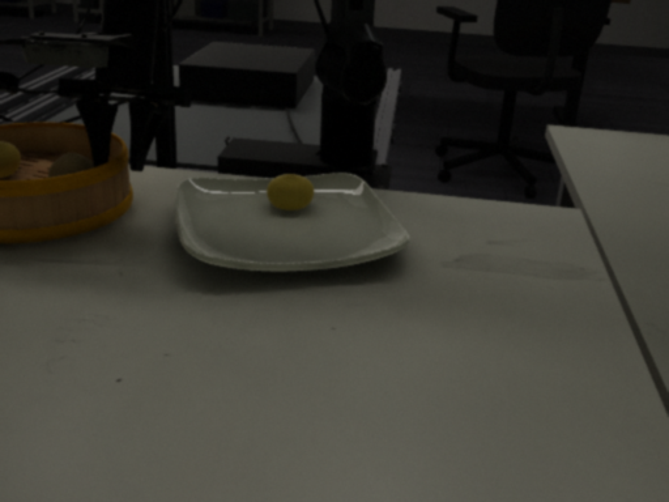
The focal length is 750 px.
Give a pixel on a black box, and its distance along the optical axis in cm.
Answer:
(241, 85), 145.0 cm

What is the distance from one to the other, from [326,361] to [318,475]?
0.131 meters

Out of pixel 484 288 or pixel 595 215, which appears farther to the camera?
pixel 595 215

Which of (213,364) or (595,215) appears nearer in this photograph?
(213,364)

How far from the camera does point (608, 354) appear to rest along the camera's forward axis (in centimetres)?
63.5

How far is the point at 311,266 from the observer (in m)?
0.718

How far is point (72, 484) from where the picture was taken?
46.7 cm

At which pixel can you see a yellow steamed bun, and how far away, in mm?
[292,199], 852 mm

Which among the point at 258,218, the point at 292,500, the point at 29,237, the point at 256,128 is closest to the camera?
the point at 292,500

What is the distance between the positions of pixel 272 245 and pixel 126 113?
715mm

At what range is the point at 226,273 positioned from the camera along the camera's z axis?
73.4 centimetres

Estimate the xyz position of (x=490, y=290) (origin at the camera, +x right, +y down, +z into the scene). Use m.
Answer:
(0.151, 0.039, 0.730)

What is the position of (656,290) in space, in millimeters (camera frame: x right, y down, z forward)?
(323, 40, 757)

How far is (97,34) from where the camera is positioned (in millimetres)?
782

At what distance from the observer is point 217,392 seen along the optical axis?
1.836 ft

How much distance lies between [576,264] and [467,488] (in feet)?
1.248

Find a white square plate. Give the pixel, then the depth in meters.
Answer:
[265, 243], 0.782 meters

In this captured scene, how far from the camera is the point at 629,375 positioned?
60.8 centimetres

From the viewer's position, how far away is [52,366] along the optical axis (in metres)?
0.579

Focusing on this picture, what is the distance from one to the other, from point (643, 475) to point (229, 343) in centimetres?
32.4
